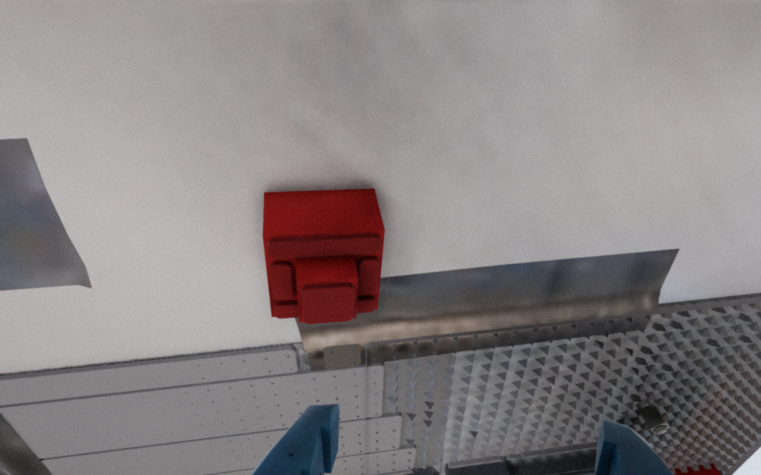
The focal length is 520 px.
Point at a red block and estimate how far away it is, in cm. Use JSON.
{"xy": [309, 247], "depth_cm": 13.6}
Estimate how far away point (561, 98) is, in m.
0.143
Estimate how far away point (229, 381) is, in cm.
19.9
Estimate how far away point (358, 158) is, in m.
0.145
